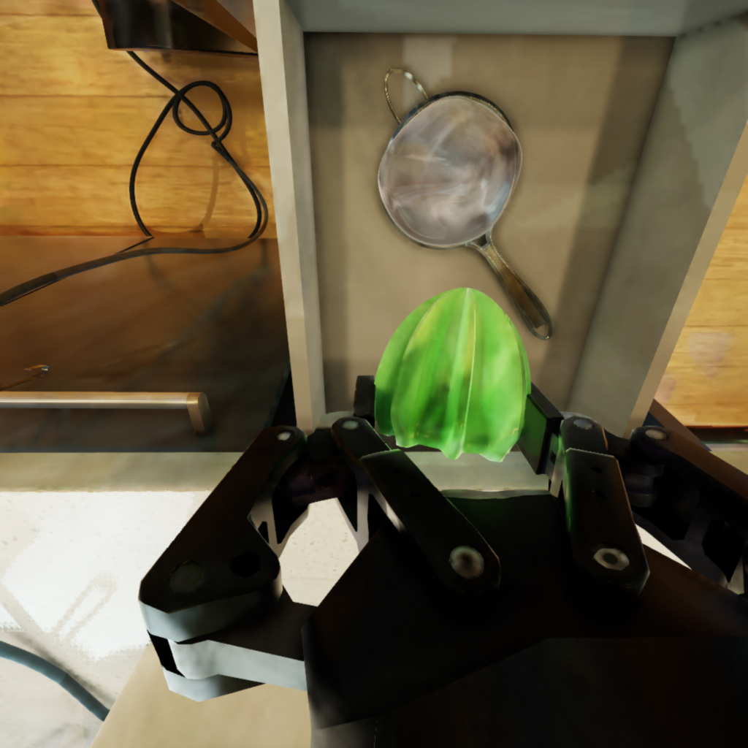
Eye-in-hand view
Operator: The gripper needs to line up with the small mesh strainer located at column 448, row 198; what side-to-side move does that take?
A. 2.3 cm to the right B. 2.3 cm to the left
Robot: A
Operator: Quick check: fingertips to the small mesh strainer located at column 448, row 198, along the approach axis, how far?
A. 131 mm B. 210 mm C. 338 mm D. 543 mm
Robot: A
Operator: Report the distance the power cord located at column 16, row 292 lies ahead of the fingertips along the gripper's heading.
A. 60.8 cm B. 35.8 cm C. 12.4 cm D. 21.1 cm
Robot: D
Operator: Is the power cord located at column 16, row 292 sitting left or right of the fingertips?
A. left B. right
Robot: A
